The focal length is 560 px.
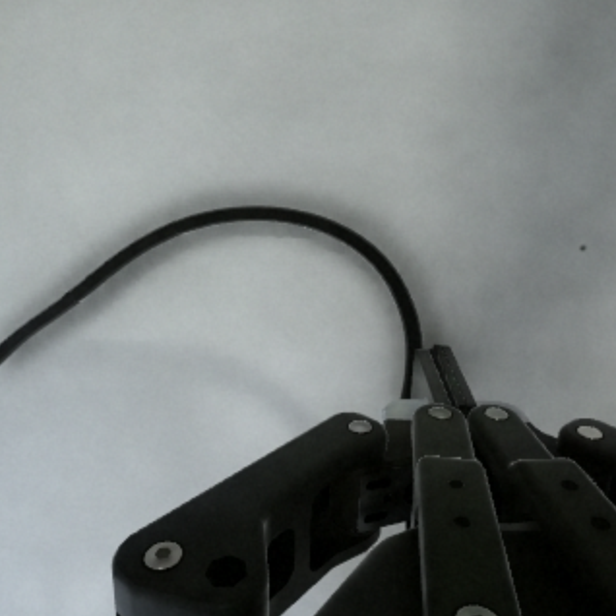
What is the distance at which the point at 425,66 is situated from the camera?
144 mm

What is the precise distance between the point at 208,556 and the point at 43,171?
0.12 meters

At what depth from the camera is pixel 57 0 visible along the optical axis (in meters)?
0.14

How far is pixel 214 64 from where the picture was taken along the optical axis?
148 millimetres

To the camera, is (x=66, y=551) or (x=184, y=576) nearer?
(x=184, y=576)

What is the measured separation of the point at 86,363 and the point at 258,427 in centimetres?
5.8

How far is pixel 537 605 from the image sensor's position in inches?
3.13

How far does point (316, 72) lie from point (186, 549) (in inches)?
4.64

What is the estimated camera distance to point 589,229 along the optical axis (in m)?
0.16

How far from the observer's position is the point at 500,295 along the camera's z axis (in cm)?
16.5

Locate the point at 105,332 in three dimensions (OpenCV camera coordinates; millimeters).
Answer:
(-62, 7, 176)

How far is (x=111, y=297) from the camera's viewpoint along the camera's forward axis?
0.17 meters

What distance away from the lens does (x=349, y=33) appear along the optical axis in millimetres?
143

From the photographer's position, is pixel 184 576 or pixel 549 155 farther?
pixel 549 155

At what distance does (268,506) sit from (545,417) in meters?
0.12

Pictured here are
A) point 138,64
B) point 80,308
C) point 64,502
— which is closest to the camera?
point 138,64

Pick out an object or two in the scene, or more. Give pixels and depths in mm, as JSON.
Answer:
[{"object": "black power cord", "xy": [401, 287], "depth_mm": 160}]

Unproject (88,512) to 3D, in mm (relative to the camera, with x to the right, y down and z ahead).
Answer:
(-74, 69, 199)
